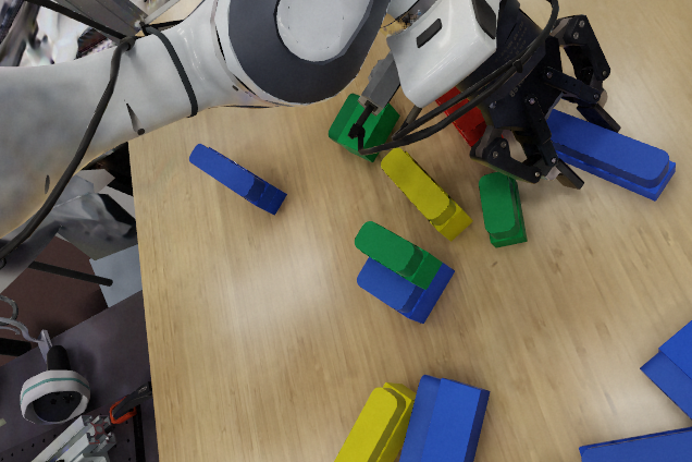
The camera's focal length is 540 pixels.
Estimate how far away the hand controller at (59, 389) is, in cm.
78.1
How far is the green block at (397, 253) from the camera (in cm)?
52.2
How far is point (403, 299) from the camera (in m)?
0.499
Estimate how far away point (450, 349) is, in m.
0.527
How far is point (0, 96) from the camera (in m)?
0.298
